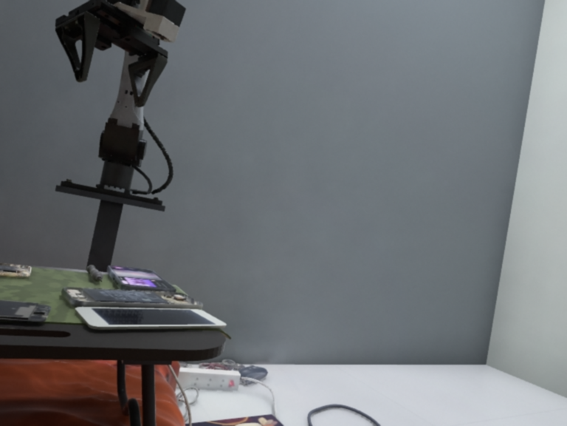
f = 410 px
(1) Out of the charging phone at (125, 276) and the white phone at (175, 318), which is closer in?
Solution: the white phone
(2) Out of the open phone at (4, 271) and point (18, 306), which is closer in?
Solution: point (18, 306)
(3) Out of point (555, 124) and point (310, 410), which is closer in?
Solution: point (310, 410)
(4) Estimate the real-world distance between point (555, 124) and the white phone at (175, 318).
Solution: 2.01 meters
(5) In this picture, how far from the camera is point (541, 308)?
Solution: 1.76 meters
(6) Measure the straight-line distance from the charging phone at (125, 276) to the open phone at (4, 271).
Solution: 0.16 meters
